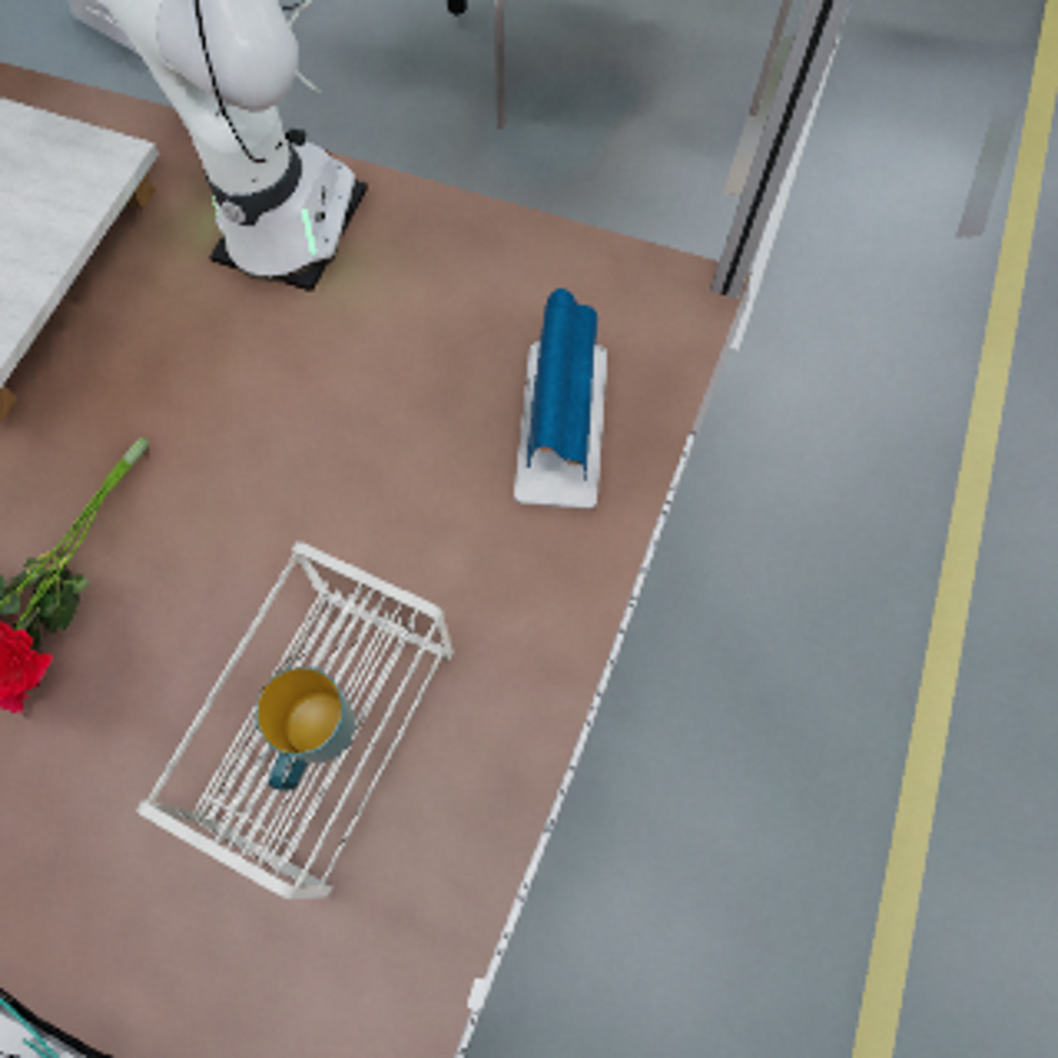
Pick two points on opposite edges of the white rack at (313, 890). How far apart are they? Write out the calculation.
True size: about 30.5 cm
Edge pixels: (225, 864), (388, 583)
Size in the image = sqrt((388 - 225)^2 + (864 - 583)^2) = 325 px
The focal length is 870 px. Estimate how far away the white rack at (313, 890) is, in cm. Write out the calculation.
Depth = focal length * true size / size in the image = 870 * 30.5 / 325 = 81.6 cm
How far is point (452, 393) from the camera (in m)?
1.171
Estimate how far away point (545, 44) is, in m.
2.360
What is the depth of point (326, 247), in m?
1.234
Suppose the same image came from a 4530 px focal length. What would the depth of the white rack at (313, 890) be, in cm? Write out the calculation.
Depth = focal length * true size / size in the image = 4530 * 30.5 / 325 = 425.1 cm
